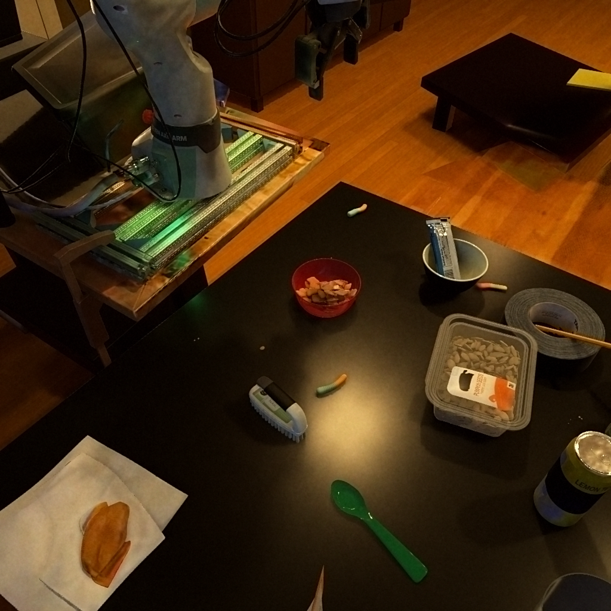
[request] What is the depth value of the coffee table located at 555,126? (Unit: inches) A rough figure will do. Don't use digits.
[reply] Ninety-four inches.
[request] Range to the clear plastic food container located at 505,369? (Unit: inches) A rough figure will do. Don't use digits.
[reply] Thirty-one inches.
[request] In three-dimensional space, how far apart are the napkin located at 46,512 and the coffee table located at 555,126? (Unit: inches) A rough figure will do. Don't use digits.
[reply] Ninety-seven inches.
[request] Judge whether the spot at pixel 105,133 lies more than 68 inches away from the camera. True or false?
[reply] False.
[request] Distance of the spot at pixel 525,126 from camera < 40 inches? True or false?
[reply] False.
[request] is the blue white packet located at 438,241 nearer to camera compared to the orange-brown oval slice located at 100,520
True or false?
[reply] False.
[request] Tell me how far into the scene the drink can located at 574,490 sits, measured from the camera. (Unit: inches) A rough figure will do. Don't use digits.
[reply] Twenty-four inches.
